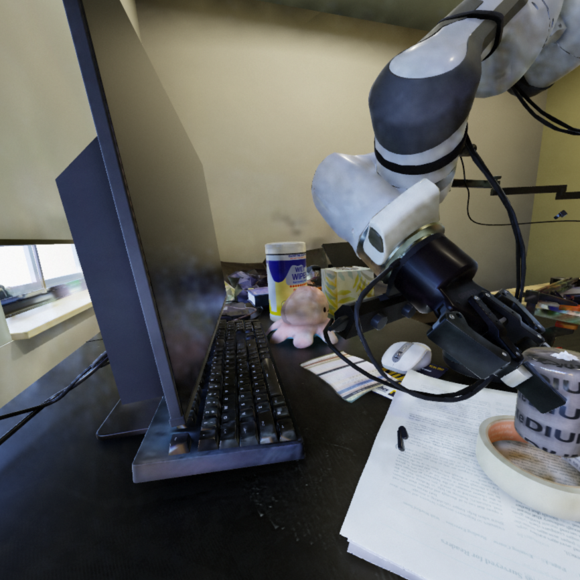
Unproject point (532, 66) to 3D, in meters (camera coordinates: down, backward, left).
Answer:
(-0.373, -0.457, -0.411)

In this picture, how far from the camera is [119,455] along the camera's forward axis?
0.311m

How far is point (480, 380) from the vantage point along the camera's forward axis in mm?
291

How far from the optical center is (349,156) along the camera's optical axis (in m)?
0.368

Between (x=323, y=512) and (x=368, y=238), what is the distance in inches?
9.86

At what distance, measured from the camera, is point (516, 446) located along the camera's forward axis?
0.263 m

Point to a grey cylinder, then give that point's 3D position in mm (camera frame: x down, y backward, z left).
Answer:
[567, 425], at (106, -198, -217)

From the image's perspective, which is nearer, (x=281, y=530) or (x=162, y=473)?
(x=281, y=530)

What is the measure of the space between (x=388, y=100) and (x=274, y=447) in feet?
1.140

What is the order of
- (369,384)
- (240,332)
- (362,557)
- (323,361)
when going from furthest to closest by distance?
(240,332), (323,361), (369,384), (362,557)

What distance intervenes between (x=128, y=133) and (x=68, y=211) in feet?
0.206

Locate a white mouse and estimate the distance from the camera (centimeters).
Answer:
[415, 357], 42.6 centimeters

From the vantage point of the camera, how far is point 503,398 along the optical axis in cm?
34.1

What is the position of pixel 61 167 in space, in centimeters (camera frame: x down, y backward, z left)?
(-42.0, -105.0, 77.5)

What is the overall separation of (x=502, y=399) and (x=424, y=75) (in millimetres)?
379

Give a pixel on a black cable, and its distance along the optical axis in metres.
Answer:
(12,430), 0.337 metres

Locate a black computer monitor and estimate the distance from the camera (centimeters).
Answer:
(171, 323), 21.2 centimeters

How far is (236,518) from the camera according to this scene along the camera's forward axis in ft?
0.737

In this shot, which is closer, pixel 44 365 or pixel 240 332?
pixel 240 332

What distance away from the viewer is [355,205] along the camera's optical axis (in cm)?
32.1

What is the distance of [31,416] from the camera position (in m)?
0.362

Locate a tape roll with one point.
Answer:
(569, 499)
